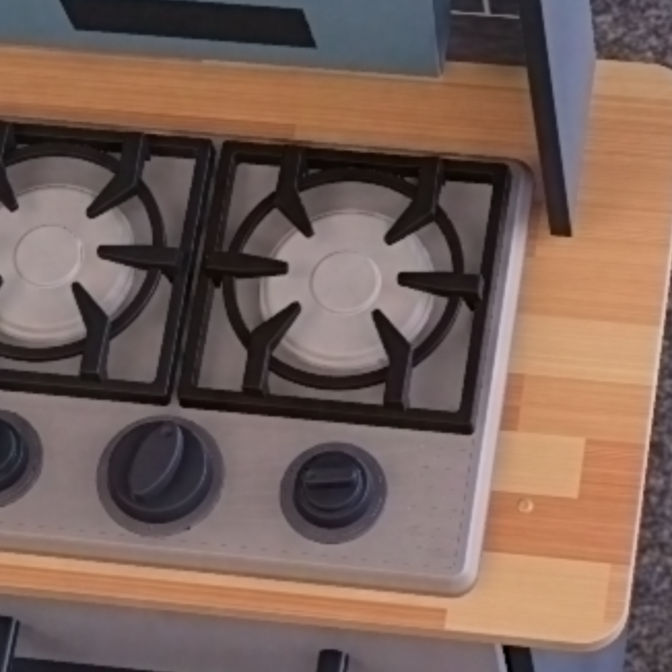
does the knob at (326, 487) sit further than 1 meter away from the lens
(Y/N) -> Y
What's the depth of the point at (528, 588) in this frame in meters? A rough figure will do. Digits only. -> 1.9
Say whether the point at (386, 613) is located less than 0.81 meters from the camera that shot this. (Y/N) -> N
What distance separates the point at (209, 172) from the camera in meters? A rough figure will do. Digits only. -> 2.0
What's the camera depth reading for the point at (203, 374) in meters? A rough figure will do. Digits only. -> 1.9
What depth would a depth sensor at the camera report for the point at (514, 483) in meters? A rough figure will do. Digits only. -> 1.9
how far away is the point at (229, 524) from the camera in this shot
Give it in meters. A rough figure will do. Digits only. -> 1.9
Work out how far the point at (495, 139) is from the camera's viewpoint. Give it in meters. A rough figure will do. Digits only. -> 2.0
